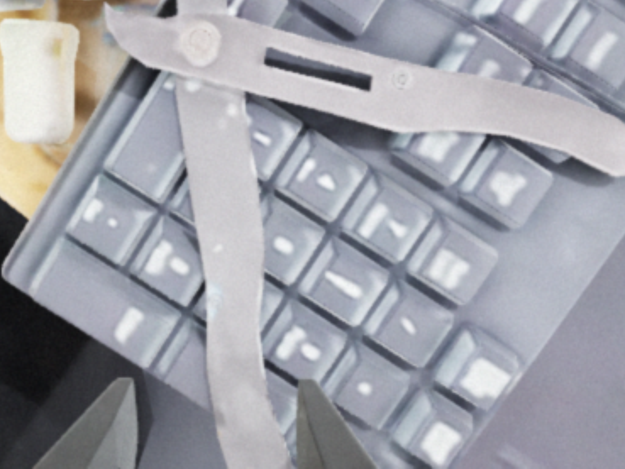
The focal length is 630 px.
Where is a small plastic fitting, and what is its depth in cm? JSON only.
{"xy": [49, 117], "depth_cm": 16.2}
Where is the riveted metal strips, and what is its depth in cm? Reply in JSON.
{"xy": [237, 259], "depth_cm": 15.2}
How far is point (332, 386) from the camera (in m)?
0.159
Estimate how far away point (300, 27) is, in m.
0.154
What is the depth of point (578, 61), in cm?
14.6
